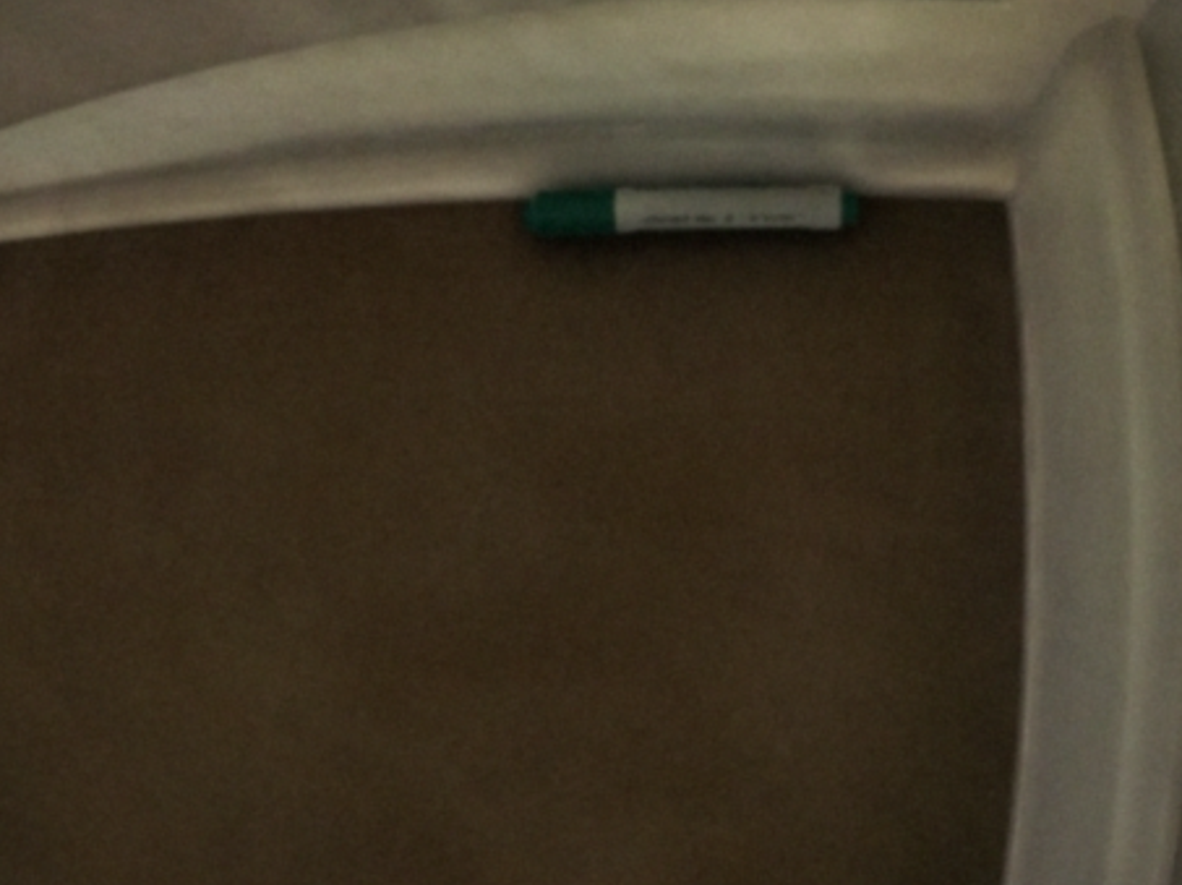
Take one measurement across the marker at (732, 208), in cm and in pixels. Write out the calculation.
Physical size ≈ 12.3 cm
Edge pixels: (522, 212), (858, 206)
Apparent size = √((858 − 522)² + (212 − 206)²) = 336 px
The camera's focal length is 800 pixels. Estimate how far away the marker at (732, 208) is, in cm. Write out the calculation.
Depth = focal length × physical size / apparent size = 800 × 12.3 / 336 = 29.3 cm
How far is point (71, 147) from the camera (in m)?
0.287
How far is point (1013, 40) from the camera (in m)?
0.223
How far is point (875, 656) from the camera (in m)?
0.266
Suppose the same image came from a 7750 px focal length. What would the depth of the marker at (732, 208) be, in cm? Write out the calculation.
Depth = focal length × physical size / apparent size = 7750 × 12.3 / 336 = 283.7 cm
